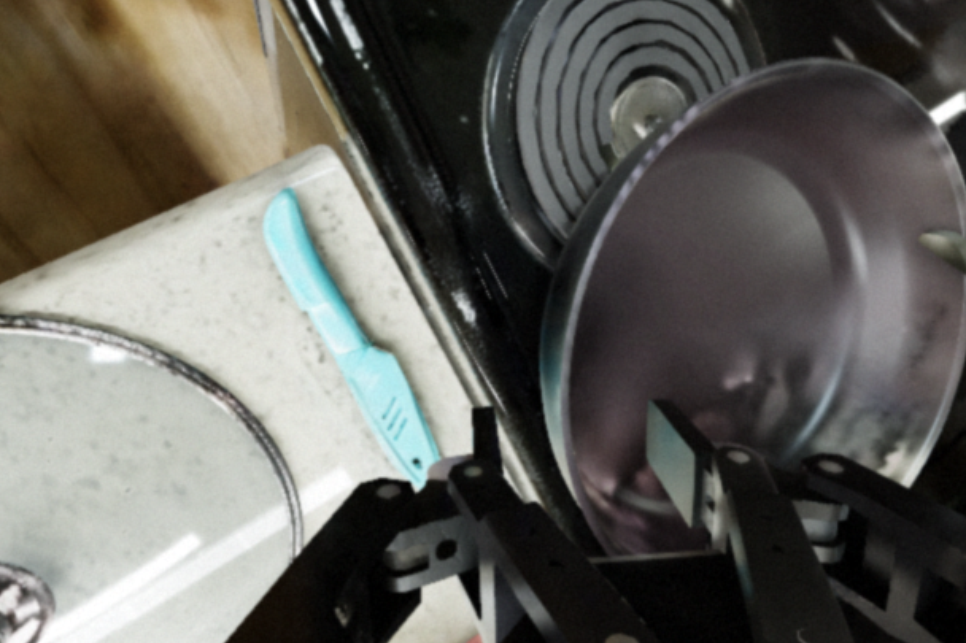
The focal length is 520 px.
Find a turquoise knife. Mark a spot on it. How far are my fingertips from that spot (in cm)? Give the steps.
Where the fingertips would meet: pixel (570, 428), depth ≈ 17.0 cm
Turquoise knife: pixel (288, 259), depth ≈ 26.3 cm
Ahead = object depth − fingertip depth = 26.3 − 17.0 = 9.3 cm
Right of the fingertips ≈ -13.3 cm
Down from the fingertips ≈ -6.4 cm
Straight-line distance = √(ahead² + right² + down²) = √(9.3² + (-13.3)² + (-6.4)²) = 17.4 cm
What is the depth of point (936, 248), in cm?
30.6
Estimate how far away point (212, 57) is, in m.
0.94
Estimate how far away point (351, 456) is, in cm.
30.8
